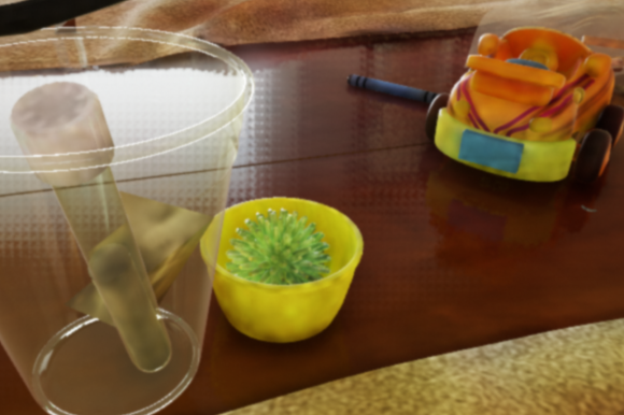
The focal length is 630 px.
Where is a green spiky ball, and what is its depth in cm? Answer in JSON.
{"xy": [283, 244], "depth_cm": 22.1}
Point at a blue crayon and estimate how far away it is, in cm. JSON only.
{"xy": [425, 97], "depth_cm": 43.0}
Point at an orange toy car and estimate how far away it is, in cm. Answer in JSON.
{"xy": [543, 102], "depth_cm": 30.9}
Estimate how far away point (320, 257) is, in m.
0.23
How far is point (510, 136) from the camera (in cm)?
31.7
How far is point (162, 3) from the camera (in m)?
0.58
